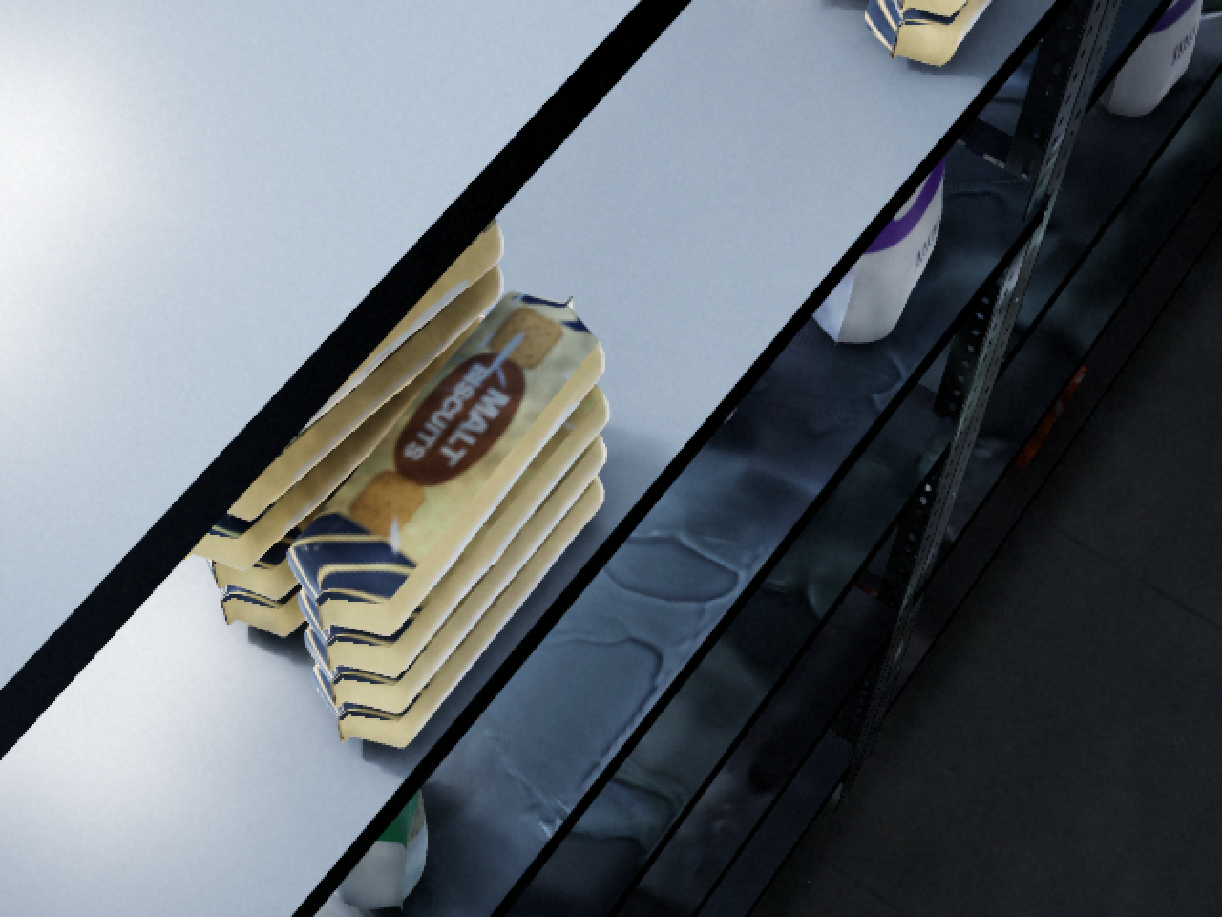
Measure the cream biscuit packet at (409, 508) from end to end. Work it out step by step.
True size ≈ 19.6 cm
Edge pixels: (318, 618), (574, 312)
Size in pixels = √((574 − 318)² + (618 − 312)²) = 399 px
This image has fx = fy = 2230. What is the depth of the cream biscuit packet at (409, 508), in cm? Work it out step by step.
Depth = focal length × true size / size in pixels = 2230 × 19.6 / 399 = 109.5 cm
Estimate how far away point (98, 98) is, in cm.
83.4
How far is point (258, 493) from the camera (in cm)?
104.0
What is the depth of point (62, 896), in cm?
109.5
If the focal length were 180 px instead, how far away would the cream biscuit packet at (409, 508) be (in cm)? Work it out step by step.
Depth = focal length × true size / size in pixels = 180 × 19.6 / 399 = 8.8 cm
